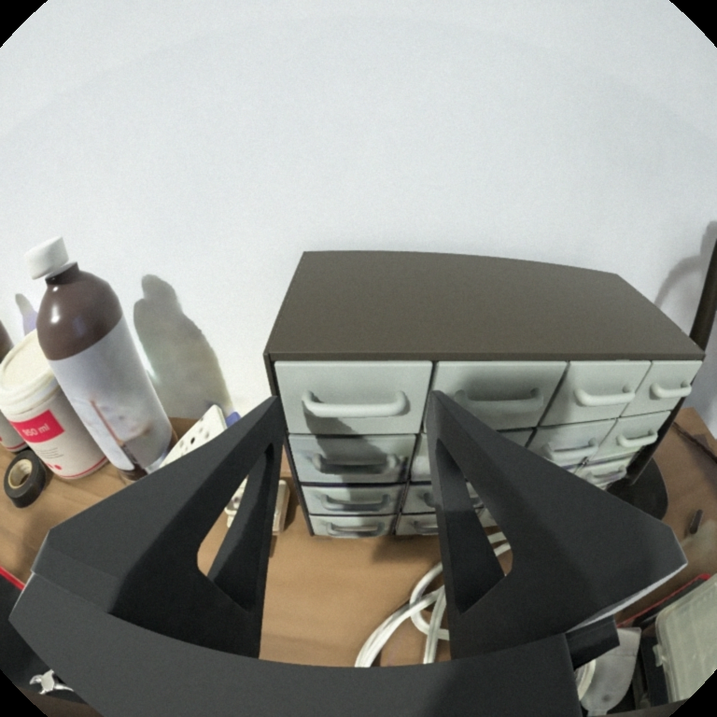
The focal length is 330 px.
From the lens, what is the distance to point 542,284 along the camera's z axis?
0.500 ft

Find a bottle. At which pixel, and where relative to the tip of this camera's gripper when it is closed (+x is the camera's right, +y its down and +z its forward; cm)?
(106,406), offset (-16.3, 1.5, 6.8)

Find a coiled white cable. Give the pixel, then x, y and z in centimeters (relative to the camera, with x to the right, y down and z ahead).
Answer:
[371,652], at (0.7, 15.6, 12.4)

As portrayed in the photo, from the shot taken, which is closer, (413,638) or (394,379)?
(394,379)

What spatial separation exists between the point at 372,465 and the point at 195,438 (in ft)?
0.50

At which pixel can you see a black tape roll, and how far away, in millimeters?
(21, 467), 192 millimeters

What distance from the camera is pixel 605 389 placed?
0.12 metres

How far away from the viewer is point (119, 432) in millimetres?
182

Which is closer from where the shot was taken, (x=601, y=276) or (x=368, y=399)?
(x=368, y=399)

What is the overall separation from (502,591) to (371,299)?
0.11m

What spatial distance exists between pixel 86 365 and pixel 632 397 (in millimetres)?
287

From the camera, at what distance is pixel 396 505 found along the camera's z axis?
6.61 inches

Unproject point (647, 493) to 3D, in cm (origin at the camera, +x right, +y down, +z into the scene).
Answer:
(24.4, 11.4, 18.3)

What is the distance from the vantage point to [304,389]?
0.11 meters

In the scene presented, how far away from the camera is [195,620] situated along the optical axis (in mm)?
38

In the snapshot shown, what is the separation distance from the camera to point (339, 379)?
0.358ft

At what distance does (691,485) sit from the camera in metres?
0.19

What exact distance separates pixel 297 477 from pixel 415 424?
6.7 centimetres

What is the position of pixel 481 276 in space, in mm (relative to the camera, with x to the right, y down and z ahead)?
(62, -41, 154)

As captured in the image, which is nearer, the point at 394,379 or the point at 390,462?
the point at 394,379
